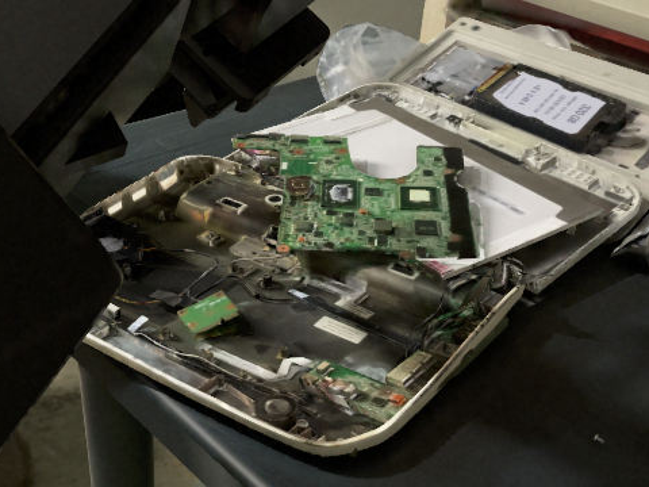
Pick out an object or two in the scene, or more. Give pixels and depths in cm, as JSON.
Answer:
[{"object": "small green wifi card", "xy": [218, 311], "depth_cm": 58.3}, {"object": "green motherboard", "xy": [330, 196], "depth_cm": 66.4}, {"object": "hard drive", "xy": [563, 107], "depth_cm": 79.8}]

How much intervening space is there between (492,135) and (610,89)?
4.66 inches

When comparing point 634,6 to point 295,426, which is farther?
point 634,6

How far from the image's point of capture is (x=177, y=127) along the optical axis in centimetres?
84.9

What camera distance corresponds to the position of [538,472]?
1.630 feet

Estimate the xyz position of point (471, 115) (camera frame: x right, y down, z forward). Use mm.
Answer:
(119, -104, 800)

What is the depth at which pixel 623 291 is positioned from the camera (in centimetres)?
65.3

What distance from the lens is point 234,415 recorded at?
504 mm

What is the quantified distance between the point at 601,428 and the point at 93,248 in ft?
1.123

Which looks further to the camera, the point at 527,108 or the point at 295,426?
the point at 527,108

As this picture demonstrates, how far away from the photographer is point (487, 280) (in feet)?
2.027

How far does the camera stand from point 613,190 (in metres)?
0.714

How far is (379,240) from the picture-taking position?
0.626 metres

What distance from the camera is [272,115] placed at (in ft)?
2.898

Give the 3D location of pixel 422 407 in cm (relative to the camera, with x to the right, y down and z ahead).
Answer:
(5.4, 9.0, 53.7)

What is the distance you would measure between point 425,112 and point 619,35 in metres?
0.217

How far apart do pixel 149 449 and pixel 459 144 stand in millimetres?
378

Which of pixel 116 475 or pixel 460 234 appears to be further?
pixel 116 475
